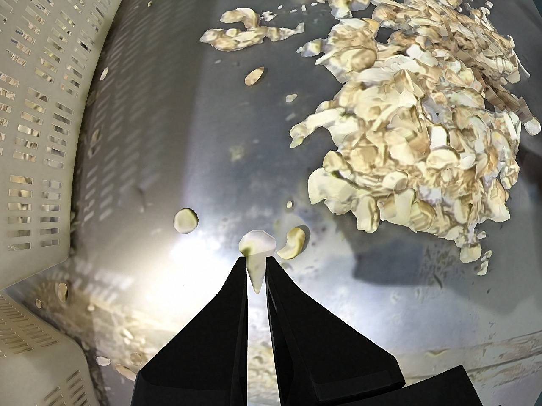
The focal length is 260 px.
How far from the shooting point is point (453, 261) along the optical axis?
0.167m

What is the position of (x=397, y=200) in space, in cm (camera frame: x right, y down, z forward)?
(9.0, -0.2, 16.6)

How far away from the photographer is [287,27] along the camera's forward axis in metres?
0.199

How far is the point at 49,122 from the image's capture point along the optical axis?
17.5cm

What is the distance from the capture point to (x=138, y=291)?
0.684ft

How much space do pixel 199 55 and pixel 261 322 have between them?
247 millimetres

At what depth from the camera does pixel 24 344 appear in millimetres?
159

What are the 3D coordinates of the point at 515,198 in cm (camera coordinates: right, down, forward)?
(22.3, -0.4, 15.8)

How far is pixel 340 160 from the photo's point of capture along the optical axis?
18.0 cm

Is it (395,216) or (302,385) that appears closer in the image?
(302,385)

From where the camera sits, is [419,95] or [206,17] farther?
[206,17]

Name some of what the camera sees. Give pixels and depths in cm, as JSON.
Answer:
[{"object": "cream crate", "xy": [39, 366], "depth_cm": 14.1}]

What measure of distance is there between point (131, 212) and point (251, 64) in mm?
173

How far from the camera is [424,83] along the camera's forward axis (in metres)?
0.165

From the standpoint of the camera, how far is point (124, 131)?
0.220 metres

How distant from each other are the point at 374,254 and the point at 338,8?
22.2 centimetres

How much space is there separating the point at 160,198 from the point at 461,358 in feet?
1.028
